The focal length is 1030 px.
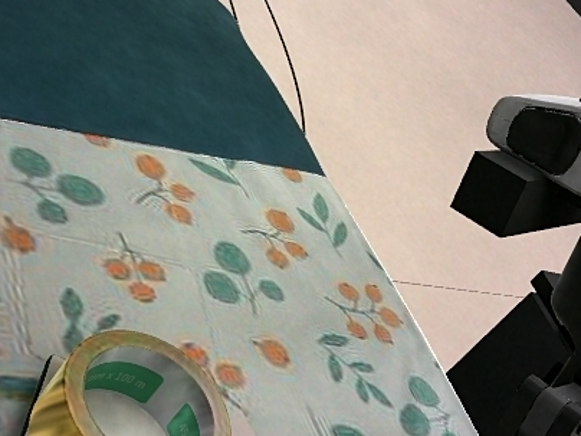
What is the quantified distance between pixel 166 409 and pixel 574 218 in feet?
0.886

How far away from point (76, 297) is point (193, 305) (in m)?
0.092

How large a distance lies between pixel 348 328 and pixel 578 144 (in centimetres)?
45.0

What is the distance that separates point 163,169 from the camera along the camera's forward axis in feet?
2.696

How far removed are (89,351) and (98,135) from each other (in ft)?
0.955

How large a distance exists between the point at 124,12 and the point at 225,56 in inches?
4.37

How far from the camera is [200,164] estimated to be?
85.7cm

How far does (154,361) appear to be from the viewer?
58.3 centimetres

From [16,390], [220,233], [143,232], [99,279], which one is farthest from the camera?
[220,233]

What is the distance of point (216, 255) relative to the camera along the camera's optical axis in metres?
0.782

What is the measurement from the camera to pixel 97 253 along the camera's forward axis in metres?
0.706

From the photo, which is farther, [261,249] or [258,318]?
[261,249]

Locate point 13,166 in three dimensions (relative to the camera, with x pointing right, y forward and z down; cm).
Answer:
(-19.4, 72.0, -3.6)

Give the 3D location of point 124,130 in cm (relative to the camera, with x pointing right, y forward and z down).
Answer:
(-13.4, 83.0, -7.1)

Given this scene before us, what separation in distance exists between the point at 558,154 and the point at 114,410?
0.315 meters

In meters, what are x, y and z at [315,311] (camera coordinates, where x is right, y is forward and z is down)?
(0.020, 0.805, 0.073)

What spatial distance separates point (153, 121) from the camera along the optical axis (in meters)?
0.863

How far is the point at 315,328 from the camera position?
0.789 metres

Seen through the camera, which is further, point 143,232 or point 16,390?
point 143,232

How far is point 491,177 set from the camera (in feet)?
1.300

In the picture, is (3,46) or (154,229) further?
(3,46)

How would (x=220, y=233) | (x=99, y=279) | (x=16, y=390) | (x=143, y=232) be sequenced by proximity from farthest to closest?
(x=220, y=233)
(x=143, y=232)
(x=99, y=279)
(x=16, y=390)

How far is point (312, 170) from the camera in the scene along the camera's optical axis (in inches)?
37.81
